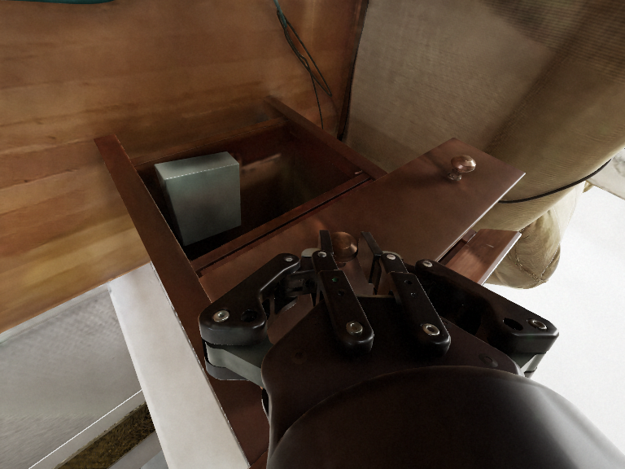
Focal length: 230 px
If you measured from the camera, would the grey rectangular block at x=194, y=181 or the point at x=418, y=43 be closer?
the grey rectangular block at x=194, y=181
Between the point at x=550, y=111 and the point at x=475, y=120, how much farther out is the latter?
13cm
Is the point at x=222, y=282 less than 30cm away from where the picture was taken? True or false?
true
